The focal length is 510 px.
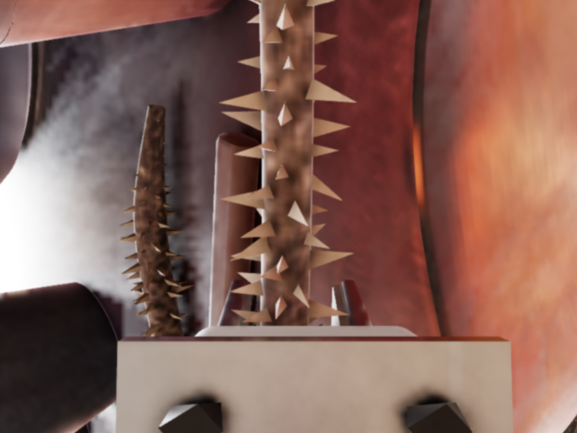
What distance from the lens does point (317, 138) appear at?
16.3cm

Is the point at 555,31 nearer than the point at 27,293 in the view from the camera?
Yes

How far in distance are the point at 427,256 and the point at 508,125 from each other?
0.199ft

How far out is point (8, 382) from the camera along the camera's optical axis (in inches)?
11.29

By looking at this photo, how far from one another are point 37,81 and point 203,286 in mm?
193

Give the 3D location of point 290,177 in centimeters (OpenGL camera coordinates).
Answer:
(0.0, 0.8, -10.5)

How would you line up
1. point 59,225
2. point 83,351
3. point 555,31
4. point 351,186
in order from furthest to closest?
1. point 59,225
2. point 83,351
3. point 555,31
4. point 351,186

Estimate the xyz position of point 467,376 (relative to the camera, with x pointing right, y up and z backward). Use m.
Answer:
(0.012, -0.011, -0.035)

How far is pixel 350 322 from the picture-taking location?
0.409ft

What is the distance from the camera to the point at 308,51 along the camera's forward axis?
0.099 meters

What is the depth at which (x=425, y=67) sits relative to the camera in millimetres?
132

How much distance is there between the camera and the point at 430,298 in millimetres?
147

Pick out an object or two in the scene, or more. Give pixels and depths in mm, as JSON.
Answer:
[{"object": "thorny branch", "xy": [152, 174], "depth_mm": 218}]

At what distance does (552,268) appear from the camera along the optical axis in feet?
0.644

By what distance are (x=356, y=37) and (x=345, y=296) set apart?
0.236ft

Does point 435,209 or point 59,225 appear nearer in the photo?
point 435,209

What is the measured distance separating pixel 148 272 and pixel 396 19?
0.154 meters

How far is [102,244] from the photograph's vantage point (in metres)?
0.320
